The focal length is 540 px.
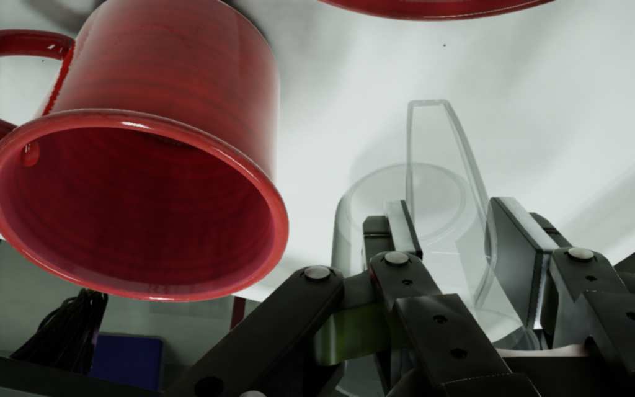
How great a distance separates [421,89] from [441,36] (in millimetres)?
26

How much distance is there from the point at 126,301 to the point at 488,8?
70.30 inches

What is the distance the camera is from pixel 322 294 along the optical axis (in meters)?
0.112

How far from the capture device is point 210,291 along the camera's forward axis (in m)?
0.198

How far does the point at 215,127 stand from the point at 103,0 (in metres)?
0.085

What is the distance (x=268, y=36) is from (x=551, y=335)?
14.5cm

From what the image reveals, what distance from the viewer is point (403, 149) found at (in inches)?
9.99

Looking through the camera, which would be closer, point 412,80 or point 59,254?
point 59,254

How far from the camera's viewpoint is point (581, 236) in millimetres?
287

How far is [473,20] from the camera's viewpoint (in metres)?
0.204

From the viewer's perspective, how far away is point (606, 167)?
0.263 m

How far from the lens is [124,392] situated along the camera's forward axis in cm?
35.8

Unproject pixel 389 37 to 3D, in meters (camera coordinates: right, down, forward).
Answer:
(0.028, -0.062, 0.209)

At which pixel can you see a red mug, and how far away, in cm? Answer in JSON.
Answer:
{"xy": [90, 177], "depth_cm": 21.1}

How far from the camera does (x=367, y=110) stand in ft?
0.774

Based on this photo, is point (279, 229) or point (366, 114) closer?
point (279, 229)

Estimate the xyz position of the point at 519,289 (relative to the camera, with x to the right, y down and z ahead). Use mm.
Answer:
(52, 23, 139)

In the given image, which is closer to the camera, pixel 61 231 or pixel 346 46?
pixel 61 231
